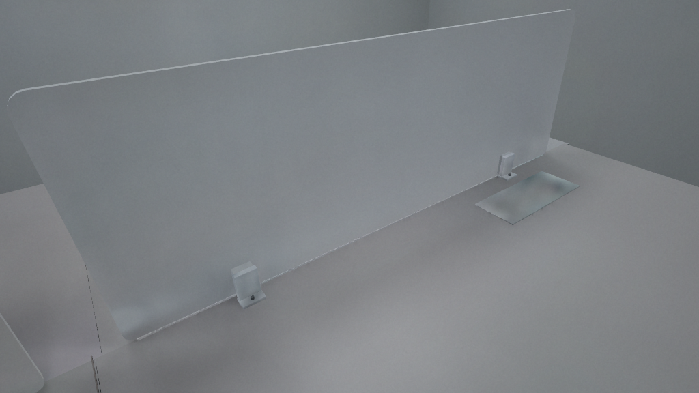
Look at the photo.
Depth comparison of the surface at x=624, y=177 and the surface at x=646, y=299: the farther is the surface at x=624, y=177.
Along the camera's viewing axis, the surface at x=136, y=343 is 0.47 metres out.
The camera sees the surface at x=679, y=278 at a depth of 0.54 metres.
